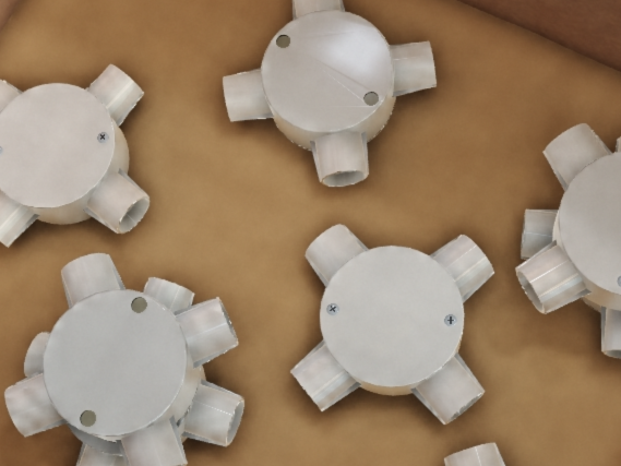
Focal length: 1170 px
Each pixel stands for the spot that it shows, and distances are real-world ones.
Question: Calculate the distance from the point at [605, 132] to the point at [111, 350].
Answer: 0.250 m or so.

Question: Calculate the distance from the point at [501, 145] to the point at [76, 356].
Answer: 0.220 m or so.

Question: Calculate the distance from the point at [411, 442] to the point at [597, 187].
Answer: 0.139 m or so.

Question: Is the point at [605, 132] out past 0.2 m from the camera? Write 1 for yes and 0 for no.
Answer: 1

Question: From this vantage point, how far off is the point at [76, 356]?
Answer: That's 0.489 m.

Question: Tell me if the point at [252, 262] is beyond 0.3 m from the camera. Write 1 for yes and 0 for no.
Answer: 1

